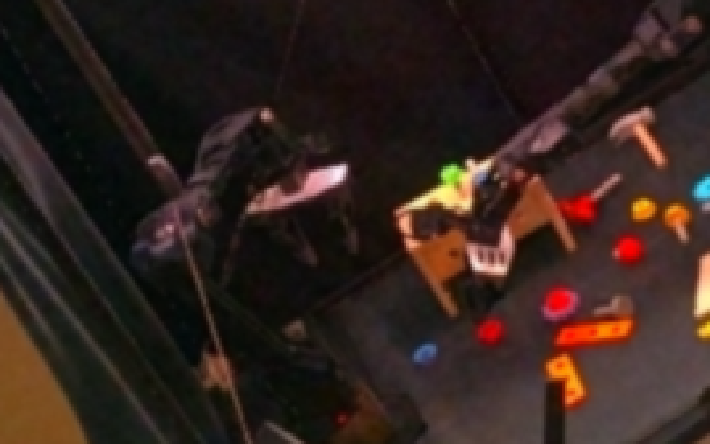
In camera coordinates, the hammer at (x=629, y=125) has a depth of 336 cm.
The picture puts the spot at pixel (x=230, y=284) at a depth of 337 cm.
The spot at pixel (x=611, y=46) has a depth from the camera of 339 cm.
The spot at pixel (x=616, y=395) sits 287 cm from the camera.
